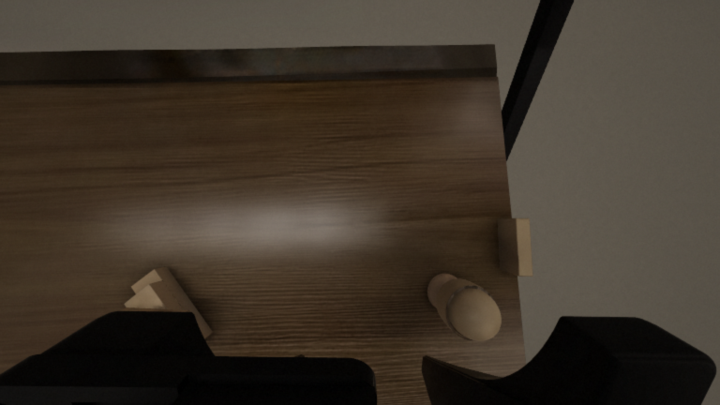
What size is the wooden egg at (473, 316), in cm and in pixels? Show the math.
Physical size ≈ 4.0 cm
Endpoints: (458, 331), (492, 298)
Size in the image = √((492 − 458)² + (331 − 298)²) = 47 px
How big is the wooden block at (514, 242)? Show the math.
Physical size ≈ 6.0 cm
Endpoints: (513, 218), (516, 275)
Size in the image = √((516 − 513)² + (275 − 218)²) = 57 px
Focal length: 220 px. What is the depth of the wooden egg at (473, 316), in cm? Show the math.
Depth = focal length × physical size ÷ size in the image = 220 × 4.0 ÷ 47 = 18.7 cm
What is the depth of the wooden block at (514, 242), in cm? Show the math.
Depth = focal length × physical size ÷ size in the image = 220 × 6.0 ÷ 57 = 23.2 cm
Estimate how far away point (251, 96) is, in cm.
26.3
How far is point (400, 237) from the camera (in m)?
0.25
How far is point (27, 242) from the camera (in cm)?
24.0
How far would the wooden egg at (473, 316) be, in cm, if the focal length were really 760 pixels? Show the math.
Depth = focal length × physical size ÷ size in the image = 760 × 4.0 ÷ 47 = 64.7 cm
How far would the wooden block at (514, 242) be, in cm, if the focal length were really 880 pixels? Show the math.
Depth = focal length × physical size ÷ size in the image = 880 × 6.0 ÷ 57 = 92.6 cm
